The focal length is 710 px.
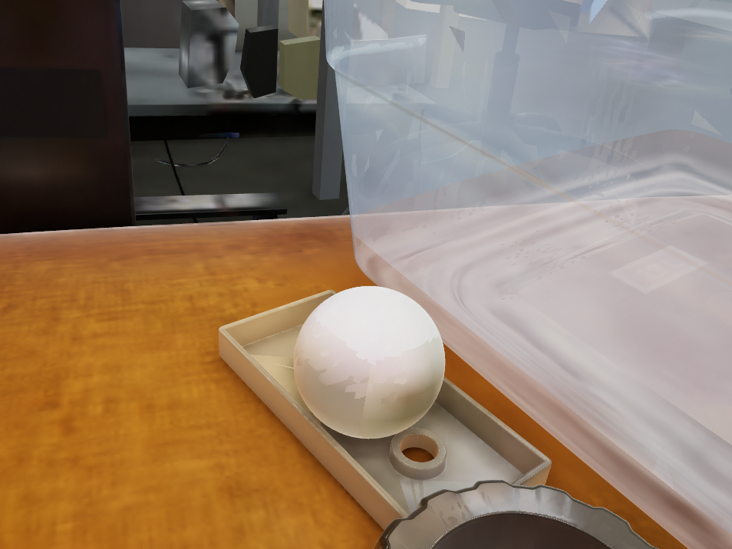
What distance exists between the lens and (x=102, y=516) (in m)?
0.152

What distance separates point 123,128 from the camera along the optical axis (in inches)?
13.68

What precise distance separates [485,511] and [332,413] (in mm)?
47

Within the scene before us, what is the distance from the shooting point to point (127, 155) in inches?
13.96

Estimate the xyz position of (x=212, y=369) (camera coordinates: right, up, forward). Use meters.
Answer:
(-0.043, -0.027, 0.198)

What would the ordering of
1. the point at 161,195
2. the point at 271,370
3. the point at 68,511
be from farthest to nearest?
the point at 161,195 → the point at 271,370 → the point at 68,511

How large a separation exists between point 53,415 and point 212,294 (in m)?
0.069

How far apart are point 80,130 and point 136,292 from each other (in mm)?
148

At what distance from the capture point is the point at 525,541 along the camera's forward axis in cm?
12.8

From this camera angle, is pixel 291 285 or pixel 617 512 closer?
pixel 617 512

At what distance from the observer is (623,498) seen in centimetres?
17.0

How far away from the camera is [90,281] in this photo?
235 millimetres

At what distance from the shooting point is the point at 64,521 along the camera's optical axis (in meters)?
0.150

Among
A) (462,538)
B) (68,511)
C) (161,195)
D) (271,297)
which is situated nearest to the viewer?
(462,538)

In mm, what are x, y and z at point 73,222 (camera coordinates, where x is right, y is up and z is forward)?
(-149, 26, 361)

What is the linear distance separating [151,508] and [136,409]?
3.3 centimetres

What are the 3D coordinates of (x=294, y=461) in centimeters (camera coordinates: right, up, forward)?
(-1.7, -4.5, 17.1)

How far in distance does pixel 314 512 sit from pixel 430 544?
0.048 m

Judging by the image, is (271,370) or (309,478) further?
(271,370)

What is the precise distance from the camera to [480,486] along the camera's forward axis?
0.425ft

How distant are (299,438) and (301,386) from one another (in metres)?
0.018

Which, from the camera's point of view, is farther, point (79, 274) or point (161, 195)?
point (161, 195)

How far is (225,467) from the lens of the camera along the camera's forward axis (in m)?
0.167
